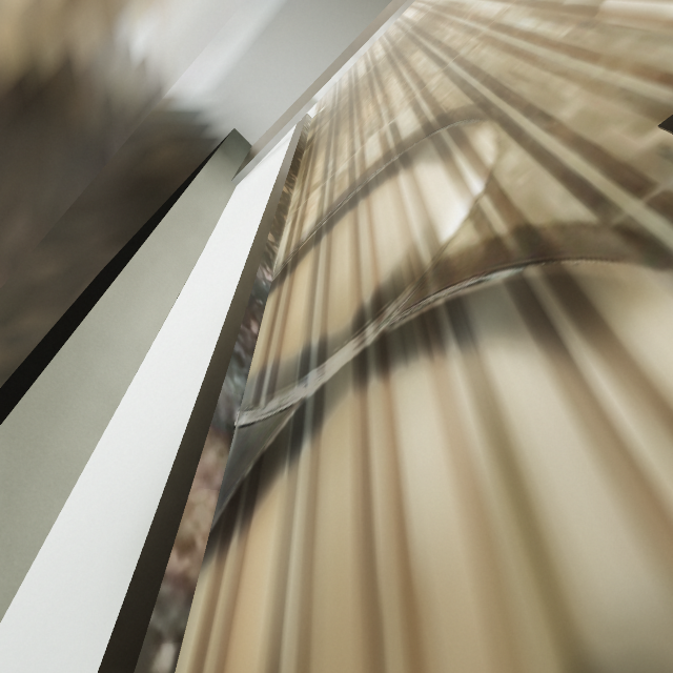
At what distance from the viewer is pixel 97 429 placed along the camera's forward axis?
0.72 meters

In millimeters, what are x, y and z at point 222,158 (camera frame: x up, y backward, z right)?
(496, -1657, -317)

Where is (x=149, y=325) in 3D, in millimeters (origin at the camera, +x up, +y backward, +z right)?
(17, -930, -291)

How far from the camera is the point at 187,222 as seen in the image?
1250 millimetres

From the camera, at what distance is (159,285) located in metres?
1.02

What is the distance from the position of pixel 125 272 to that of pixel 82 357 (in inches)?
9.07

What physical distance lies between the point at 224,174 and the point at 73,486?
1.12 meters

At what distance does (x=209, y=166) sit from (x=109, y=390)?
921mm

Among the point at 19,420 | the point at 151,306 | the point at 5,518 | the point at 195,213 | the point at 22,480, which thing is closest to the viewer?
the point at 5,518

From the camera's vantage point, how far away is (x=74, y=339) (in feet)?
2.58

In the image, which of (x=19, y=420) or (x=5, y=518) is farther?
(x=19, y=420)

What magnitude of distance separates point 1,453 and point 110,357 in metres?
0.23

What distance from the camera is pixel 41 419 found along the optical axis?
26.36 inches

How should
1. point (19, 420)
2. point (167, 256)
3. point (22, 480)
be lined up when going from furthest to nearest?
point (167, 256) > point (19, 420) > point (22, 480)

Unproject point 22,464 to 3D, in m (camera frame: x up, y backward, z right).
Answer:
(-0.132, -0.617, -0.325)

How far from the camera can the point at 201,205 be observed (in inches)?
53.32

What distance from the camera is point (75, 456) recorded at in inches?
26.48

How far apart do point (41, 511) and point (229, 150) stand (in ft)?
4.43

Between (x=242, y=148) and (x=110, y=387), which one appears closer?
(x=110, y=387)

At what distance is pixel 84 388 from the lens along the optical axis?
0.75 meters

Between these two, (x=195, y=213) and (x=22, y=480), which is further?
(x=195, y=213)

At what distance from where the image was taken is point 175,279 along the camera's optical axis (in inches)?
42.19

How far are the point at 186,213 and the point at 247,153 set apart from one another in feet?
2.21
